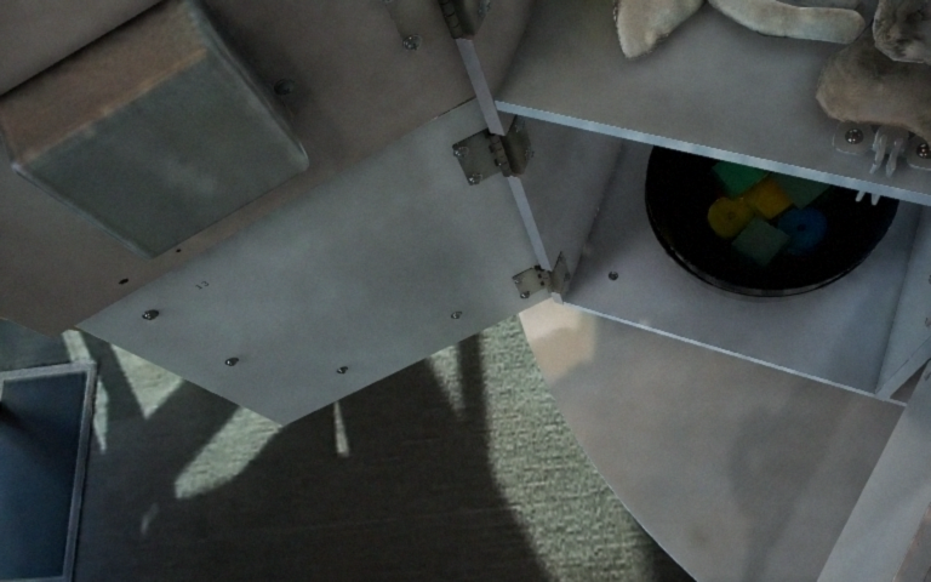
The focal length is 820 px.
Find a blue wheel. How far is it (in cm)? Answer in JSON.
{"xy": [810, 241], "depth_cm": 60.4}
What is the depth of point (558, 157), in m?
0.537
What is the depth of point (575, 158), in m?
0.577
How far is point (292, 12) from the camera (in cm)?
31.8
